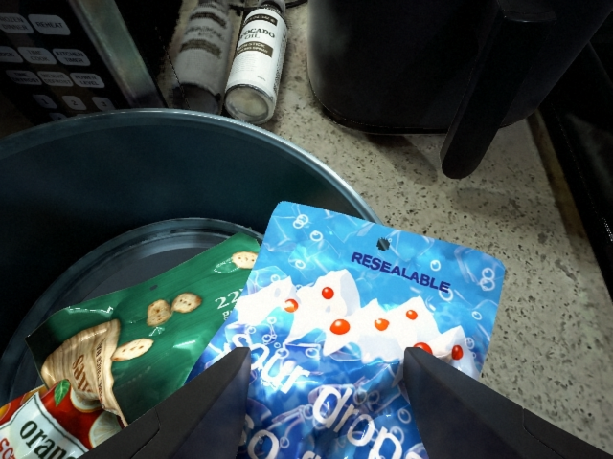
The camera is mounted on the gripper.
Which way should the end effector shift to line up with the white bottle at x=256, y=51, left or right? left
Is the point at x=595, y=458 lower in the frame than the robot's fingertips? yes
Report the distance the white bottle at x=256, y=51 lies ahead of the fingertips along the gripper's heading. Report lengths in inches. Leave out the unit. 11.0
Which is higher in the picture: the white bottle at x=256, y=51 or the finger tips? the white bottle at x=256, y=51
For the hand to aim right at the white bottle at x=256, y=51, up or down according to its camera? up
